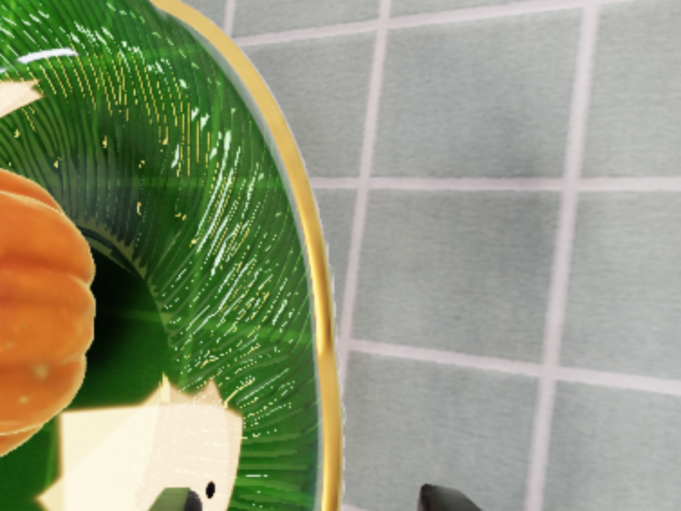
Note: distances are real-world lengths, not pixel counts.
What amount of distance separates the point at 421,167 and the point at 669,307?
6.1 centimetres

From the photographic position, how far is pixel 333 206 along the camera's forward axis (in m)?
0.181

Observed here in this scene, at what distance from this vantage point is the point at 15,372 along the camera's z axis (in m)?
0.170

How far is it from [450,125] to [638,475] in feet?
0.275

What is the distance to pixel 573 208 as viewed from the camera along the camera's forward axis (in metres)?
0.155

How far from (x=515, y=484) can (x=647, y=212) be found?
61mm

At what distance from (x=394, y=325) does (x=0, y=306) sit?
0.094 meters

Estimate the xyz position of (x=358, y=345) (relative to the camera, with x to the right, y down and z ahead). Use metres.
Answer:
(0.004, 0.022, 0.172)

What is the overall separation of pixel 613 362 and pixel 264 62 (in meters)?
0.115

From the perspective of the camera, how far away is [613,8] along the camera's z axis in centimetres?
15.7

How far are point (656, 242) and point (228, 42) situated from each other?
9.4cm

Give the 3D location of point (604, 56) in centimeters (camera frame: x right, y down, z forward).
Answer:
(5.4, -4.1, 15.6)

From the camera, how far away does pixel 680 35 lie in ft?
0.493

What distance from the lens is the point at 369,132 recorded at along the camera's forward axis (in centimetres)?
17.9

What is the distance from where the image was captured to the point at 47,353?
0.572ft

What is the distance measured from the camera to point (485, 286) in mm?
161

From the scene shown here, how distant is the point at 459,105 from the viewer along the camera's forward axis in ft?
0.555

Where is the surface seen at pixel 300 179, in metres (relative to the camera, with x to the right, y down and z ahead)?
(-0.008, -0.014, 0.138)
